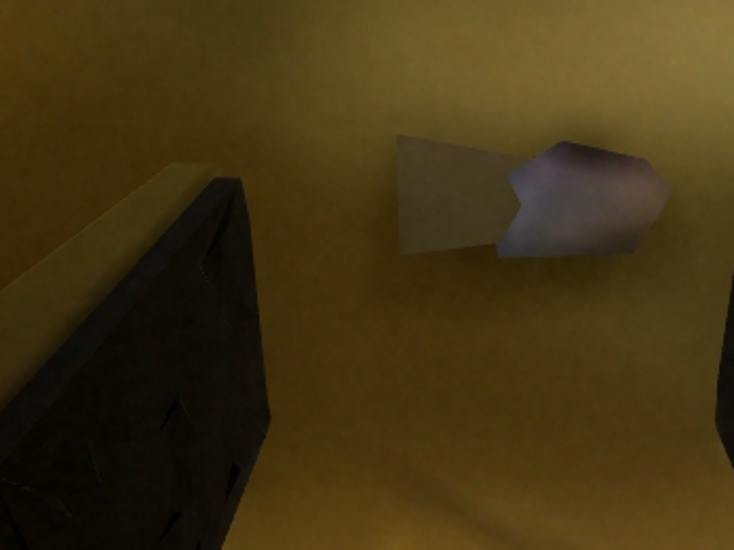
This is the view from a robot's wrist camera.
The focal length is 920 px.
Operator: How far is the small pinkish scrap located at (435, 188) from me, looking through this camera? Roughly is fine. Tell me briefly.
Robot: Close to 5 in.
